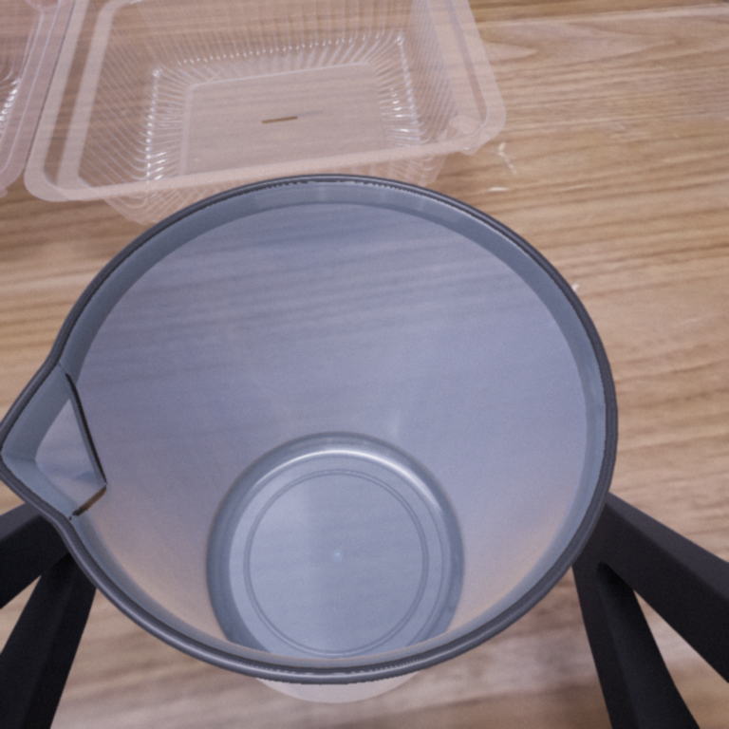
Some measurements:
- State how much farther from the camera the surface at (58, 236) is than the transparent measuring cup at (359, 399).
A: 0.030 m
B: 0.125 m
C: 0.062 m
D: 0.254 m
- C: 0.062 m
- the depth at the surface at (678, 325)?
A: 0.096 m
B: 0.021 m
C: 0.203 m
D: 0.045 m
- C: 0.203 m
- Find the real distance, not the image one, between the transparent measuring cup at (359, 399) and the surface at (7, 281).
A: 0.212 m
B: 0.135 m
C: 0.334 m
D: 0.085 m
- B: 0.135 m
